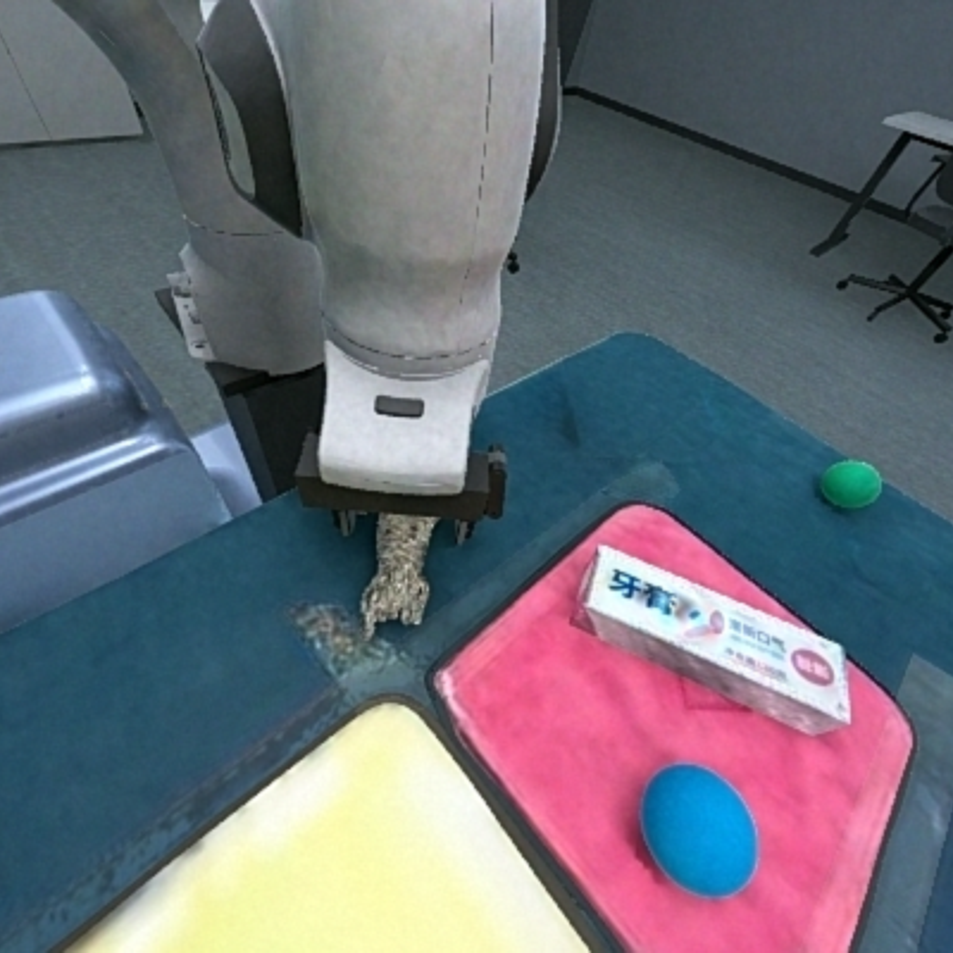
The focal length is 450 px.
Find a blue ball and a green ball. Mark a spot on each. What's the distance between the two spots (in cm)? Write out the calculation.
Blue ball: pixel (699, 837), depth ≈ 24.0 cm
Green ball: pixel (858, 480), depth ≈ 46.9 cm
Difference across the image ≈ 33.3 cm
Depth difference = 46.9 - 24.0 = 22.9 cm
Total distance = √(difference across the image² + depth difference²) = √(33.3² + 22.9²) = 40.4 cm
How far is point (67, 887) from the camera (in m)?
0.237
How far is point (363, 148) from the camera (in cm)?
14.1
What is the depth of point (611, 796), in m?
0.294
